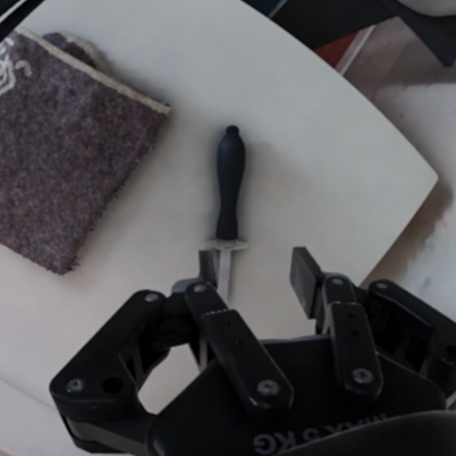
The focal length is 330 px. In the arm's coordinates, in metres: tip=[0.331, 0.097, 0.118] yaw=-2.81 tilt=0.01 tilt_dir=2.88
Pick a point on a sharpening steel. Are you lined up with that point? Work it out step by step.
Sharpening steel: at (228, 185)
Spot straight below the gripper: (229, 203)
Gap right in the picture ~ -0.002 m
Gap up in the picture ~ 0.016 m
Picture right, in the arm's axes = (cos(yaw), sin(yaw)) = (cos(-2.81), sin(-2.81)) = (-0.946, -0.326)
Picture up, in the arm's axes = (-sin(yaw), cos(yaw)) = (0.326, -0.946)
Move = gap right * picture right + gap up * picture up = -0.002 * (-0.946, -0.326) + 0.016 * (0.326, -0.946) = (0.007, -0.014) m
Target = tip + move = (0.331, 0.097) + (0.007, -0.014) = (0.338, 0.083) m
Length of the move = sqrt(0.007**2 + (-0.014)**2) = 0.016 m
Lined up (within 0.02 m)? 0.016 < 0.02, so yes
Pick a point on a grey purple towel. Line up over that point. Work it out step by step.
Grey purple towel: at (90, 135)
Spot straight below the gripper: (229, 203)
Gap right in the picture ~ -0.109 m
Gap up in the picture ~ 0.063 m
Picture right, in the arm's axes = (cos(yaw), sin(yaw)) = (cos(-2.81), sin(-2.81)) = (-0.946, -0.326)
Picture up, in the arm's axes = (-sin(yaw), cos(yaw)) = (0.326, -0.946)
Move = gap right * picture right + gap up * picture up = -0.109 * (-0.946, -0.326) + 0.063 * (0.326, -0.946) = (0.124, -0.024) m
Target = tip + move = (0.331, 0.097) + (0.124, -0.024) = (0.455, 0.073) m
Length of the move = sqrt(0.124**2 + (-0.024)**2) = 0.126 m
Lined up before moving (within 0.02 m)? 0.126 >= 0.02, so no
